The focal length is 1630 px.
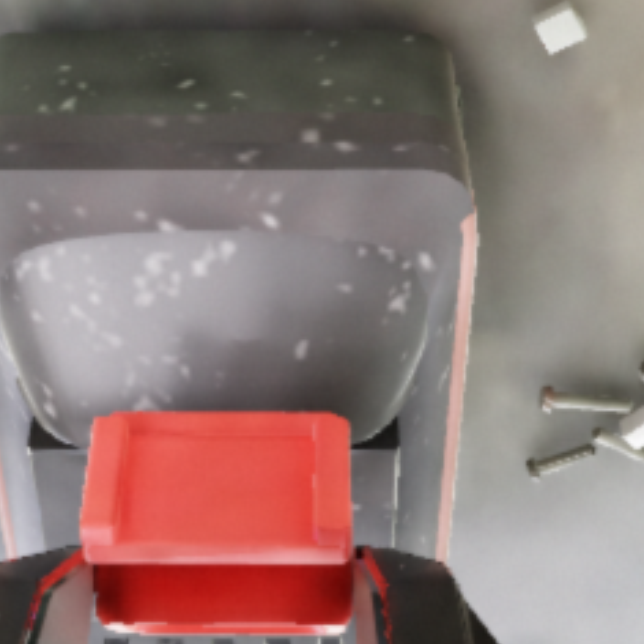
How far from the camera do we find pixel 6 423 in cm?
23.1

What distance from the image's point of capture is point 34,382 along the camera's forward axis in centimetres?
21.4

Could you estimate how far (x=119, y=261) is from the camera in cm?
20.9

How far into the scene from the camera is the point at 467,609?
0.533 ft

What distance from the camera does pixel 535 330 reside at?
27.5 centimetres

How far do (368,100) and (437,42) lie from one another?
0.019m

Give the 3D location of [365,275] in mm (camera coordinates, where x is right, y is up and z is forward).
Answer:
(6, 6, 210)

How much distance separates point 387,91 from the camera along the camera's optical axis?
0.719 ft

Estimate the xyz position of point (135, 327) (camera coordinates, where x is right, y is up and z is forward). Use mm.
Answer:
(-24, -1, 210)

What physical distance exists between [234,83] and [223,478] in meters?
0.068

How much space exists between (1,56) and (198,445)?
0.077 meters

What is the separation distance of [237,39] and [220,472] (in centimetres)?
7.8

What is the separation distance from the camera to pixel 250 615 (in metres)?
0.180

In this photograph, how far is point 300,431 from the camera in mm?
180
